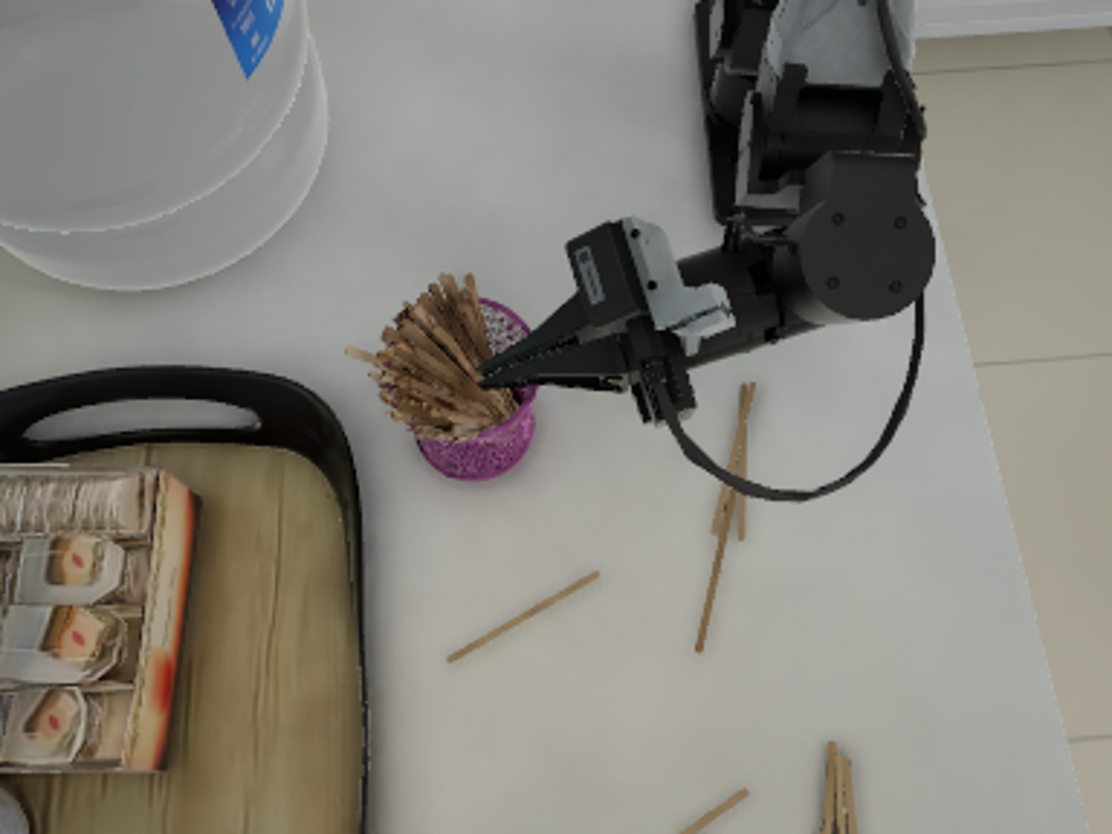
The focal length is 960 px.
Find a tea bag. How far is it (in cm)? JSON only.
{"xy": [41, 569], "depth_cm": 53.7}
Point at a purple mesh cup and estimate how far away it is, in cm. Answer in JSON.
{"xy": [467, 470], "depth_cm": 60.9}
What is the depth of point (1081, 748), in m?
1.395
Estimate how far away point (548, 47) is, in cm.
74.8
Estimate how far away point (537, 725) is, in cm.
57.6
